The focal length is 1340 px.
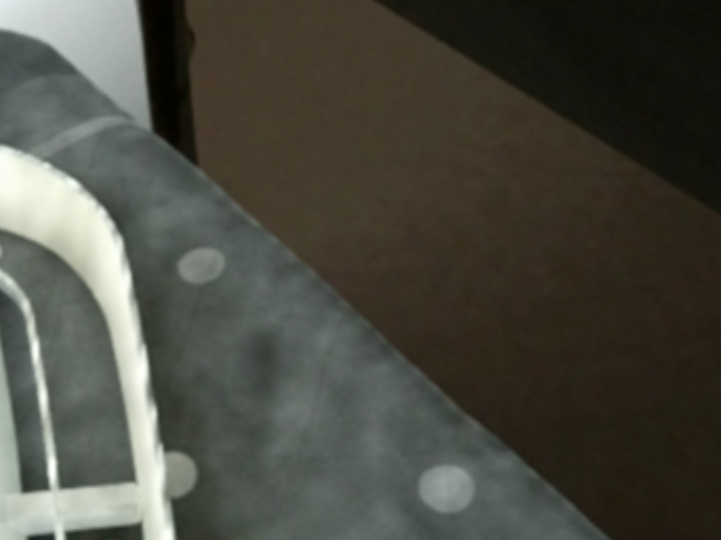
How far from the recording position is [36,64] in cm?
30.3

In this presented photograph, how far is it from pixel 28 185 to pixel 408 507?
0.10 meters

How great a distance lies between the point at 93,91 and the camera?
304mm

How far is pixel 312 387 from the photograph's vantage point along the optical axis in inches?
9.57

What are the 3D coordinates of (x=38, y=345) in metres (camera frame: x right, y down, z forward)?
(-0.061, 0.014, 0.247)

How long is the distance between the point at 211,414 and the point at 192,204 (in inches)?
2.16

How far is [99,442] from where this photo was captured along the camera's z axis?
23.3 cm

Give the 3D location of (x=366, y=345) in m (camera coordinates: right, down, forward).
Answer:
(0.001, 0.014, 0.251)

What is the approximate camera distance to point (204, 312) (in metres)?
0.26

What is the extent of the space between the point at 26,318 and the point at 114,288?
0.02m

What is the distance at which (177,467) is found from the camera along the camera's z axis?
0.23 meters

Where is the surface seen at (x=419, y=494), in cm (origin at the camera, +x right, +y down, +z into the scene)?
(1.0, 3.8, 22.7)

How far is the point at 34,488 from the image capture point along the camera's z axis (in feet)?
0.74

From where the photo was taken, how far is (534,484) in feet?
0.77

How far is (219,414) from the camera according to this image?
0.24m
